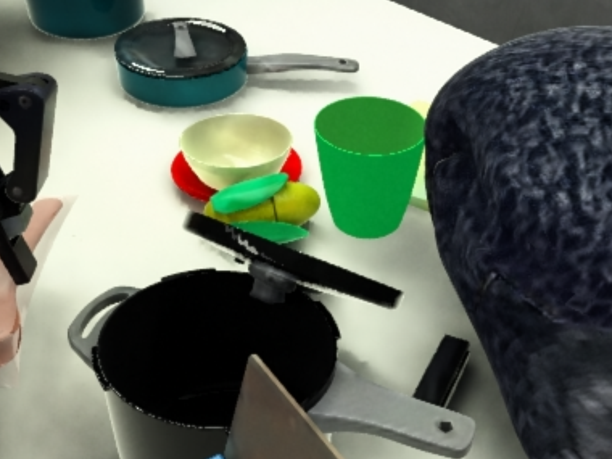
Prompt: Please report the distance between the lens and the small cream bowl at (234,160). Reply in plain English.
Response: 0.685 meters or so.

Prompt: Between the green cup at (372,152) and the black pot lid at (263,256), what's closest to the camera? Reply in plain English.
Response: The black pot lid.

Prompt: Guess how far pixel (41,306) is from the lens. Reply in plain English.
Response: It's roughly 0.570 meters from the lens.

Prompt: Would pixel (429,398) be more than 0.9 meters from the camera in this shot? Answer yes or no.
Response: no

